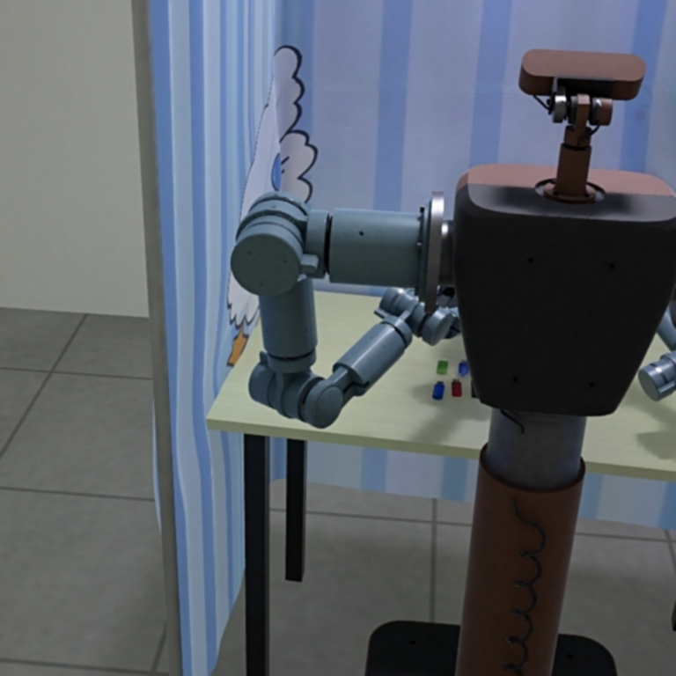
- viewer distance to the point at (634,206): 144 cm
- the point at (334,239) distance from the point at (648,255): 40 cm
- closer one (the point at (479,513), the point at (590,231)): the point at (590,231)
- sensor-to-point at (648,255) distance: 141 cm
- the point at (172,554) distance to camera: 172 cm
